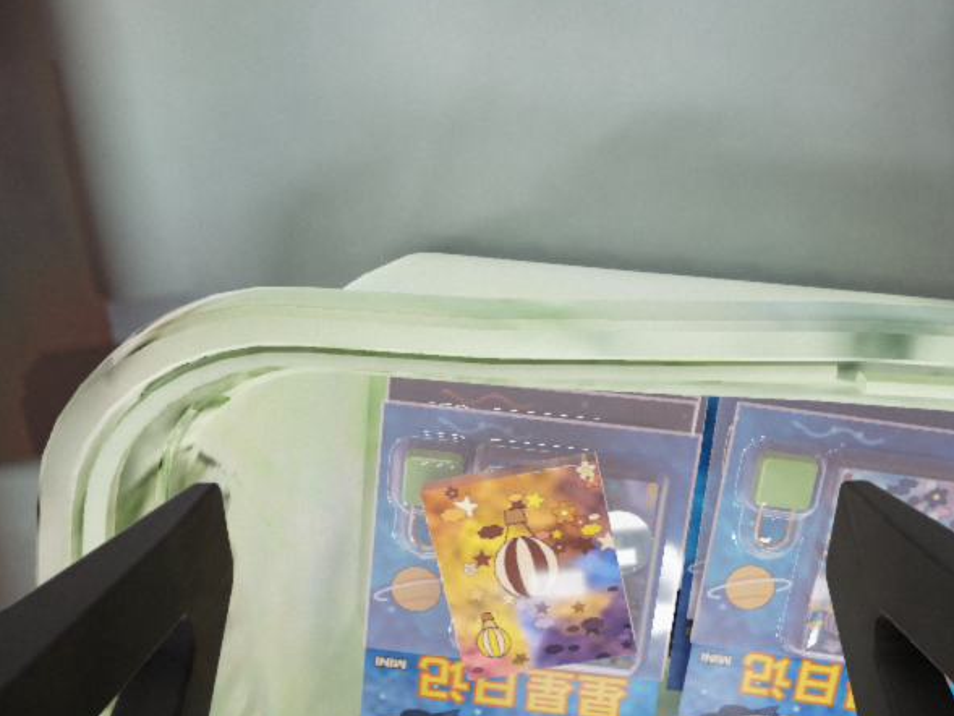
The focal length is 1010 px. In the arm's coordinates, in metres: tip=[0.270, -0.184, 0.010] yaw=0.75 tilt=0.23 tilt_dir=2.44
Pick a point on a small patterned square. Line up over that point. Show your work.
Small patterned square: at (533, 587)
Going straight down, the gripper lands at: (530, 334)
Error right in the picture: about 0.001 m
Error up in the picture: about -0.109 m
Picture right, in the arm's axes = (cos(yaw), sin(yaw)) = (cos(0.75), sin(0.75)) = (0.732, 0.682)
Picture up, in the arm's axes = (-sin(yaw), cos(yaw)) = (-0.682, 0.732)
Move = error right * picture right + error up * picture up = 0.001 * (0.732, 0.682) + (-0.109) * (-0.682, 0.732) = (0.075, -0.079) m
New position = tip + move = (0.270, -0.184) + (0.075, -0.079) = (0.345, -0.263) m
Length of the move = sqrt(0.075^2 + (-0.079)^2) = 0.109 m
Lined up before the move (within 0.02 m)? 0.109 >= 0.02, so no
